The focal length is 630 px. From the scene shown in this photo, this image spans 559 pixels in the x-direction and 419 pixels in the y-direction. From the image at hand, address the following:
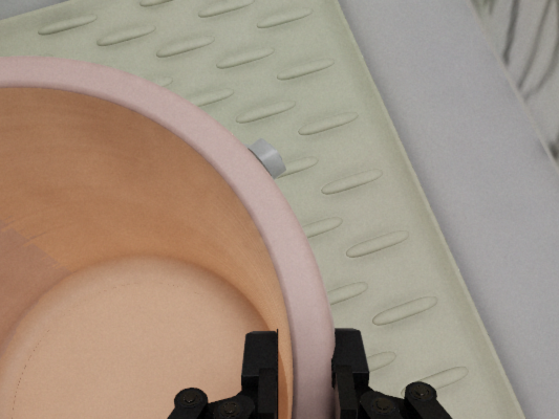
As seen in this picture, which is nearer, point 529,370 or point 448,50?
point 529,370

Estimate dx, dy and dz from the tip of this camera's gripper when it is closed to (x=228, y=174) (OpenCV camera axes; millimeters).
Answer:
(-20, -46, 0)

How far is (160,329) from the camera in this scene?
0.321m

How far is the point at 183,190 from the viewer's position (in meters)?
0.229

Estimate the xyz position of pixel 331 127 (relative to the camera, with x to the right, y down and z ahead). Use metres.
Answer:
(0.032, -0.050, 0.379)

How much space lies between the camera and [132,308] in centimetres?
32.6

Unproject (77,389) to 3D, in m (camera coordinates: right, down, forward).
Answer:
(-0.100, 0.089, 0.315)

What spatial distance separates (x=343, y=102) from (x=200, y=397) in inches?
10.67

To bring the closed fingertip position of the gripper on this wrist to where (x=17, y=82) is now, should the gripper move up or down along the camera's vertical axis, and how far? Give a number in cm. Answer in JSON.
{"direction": "up", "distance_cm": 7.5}

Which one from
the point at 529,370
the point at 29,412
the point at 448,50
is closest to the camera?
the point at 29,412

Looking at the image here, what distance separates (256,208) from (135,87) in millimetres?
53

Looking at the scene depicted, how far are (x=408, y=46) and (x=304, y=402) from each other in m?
0.304

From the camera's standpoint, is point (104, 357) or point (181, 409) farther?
point (104, 357)

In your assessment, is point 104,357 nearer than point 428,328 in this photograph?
Yes

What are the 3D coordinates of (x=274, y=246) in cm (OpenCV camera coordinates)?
(-0.1, 1.0, 16.6)

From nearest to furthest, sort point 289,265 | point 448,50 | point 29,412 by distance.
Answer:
point 289,265, point 29,412, point 448,50

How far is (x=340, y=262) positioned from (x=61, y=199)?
6.15 inches

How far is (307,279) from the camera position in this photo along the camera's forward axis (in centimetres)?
16.2

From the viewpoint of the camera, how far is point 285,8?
40.9 cm

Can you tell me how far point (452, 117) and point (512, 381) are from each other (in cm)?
15.9

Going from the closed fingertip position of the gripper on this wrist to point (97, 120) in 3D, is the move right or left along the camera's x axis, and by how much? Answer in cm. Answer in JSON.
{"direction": "left", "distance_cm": 6.4}

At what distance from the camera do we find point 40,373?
1.047 feet

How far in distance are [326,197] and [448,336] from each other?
103mm

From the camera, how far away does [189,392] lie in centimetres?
14.6

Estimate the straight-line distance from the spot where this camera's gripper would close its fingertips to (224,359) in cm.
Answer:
14.7

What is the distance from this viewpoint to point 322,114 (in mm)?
383

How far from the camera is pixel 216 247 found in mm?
272
